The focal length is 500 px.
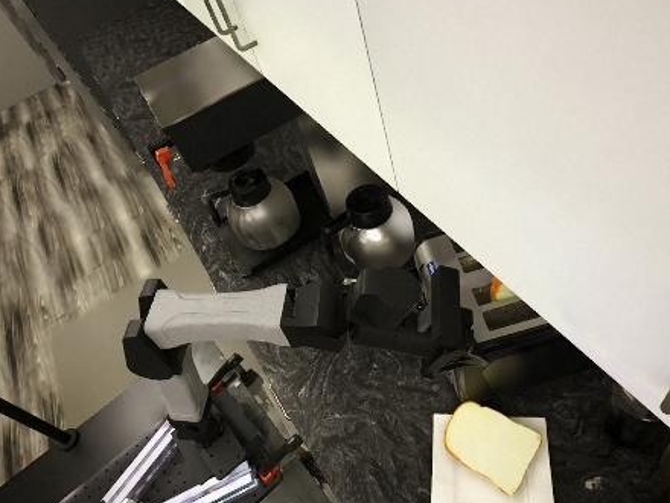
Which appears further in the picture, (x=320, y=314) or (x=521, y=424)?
(x=521, y=424)

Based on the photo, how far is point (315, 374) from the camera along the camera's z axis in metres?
0.991

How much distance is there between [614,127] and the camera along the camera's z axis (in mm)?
261

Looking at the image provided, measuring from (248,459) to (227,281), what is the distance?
0.406 m

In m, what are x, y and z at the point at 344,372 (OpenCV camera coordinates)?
(0.020, 0.237, 0.977)

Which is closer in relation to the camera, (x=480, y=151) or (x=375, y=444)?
(x=480, y=151)

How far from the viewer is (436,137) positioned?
0.443 m

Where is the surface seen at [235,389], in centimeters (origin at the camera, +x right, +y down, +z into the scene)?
(-22.8, 31.6, 115.6)

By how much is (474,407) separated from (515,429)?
72 millimetres

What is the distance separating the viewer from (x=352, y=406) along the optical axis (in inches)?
36.60

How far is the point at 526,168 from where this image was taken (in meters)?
0.351

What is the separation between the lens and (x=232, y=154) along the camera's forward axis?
1.017m

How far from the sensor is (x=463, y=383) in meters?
0.791

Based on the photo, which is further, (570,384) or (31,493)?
(31,493)

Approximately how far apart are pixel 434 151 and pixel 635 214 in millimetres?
208

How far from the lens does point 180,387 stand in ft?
2.599

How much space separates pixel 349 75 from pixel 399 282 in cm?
23.3
